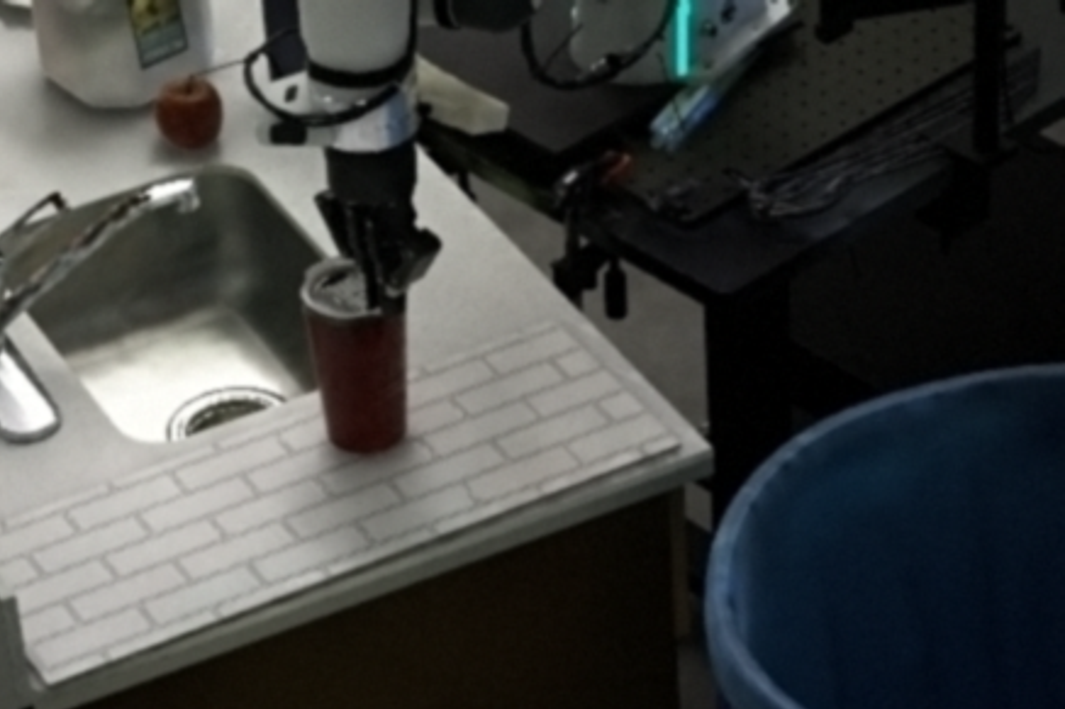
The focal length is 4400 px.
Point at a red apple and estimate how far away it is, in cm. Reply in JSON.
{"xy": [188, 115], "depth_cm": 407.6}
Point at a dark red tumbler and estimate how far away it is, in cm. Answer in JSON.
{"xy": [344, 371], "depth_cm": 364.5}
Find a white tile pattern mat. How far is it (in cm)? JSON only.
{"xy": [130, 571], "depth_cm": 360.7}
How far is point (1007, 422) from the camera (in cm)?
377.3
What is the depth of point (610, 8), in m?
4.18
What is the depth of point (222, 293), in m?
4.17
